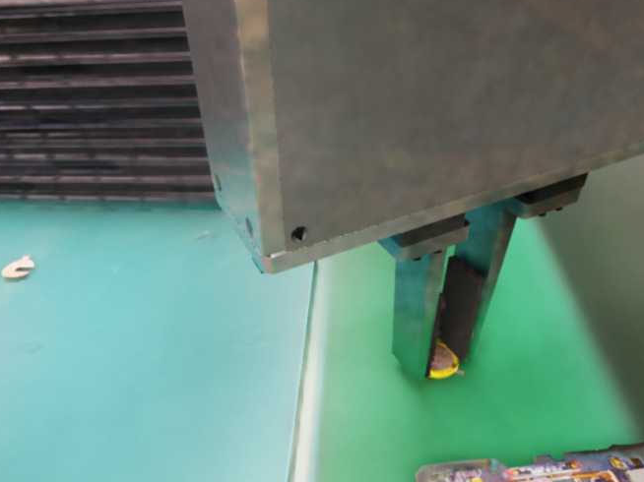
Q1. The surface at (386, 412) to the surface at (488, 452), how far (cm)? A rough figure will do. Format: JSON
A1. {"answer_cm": 4}

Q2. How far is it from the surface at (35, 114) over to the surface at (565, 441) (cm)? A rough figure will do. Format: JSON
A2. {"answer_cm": 34}

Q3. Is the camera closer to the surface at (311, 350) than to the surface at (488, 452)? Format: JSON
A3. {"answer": false}

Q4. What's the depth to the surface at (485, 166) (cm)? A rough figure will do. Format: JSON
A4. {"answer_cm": 14}

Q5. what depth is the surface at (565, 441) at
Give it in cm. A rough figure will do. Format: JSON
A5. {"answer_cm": 20}

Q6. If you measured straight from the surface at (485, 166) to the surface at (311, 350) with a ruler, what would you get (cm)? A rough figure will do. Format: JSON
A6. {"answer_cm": 13}

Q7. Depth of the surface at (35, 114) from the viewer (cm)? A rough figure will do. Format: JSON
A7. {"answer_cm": 31}

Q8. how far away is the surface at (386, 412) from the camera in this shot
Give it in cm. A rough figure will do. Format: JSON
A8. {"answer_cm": 21}

